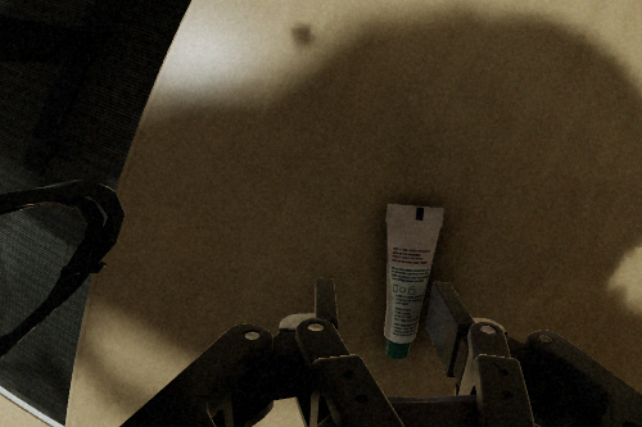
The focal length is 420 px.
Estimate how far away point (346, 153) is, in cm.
16.7
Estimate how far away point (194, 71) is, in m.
0.157
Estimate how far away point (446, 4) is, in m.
0.141
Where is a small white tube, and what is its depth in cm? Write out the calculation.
Location: (403, 276)
Edge pixels: (401, 343), (415, 206)
Size in the image = sqrt((415 - 401)**2 + (343 - 206)**2) = 138 px
Actual size ~ 5.9 cm
Distance = focal length * actual size / size in the image = 420 * 5.9 / 138 = 18.0 cm
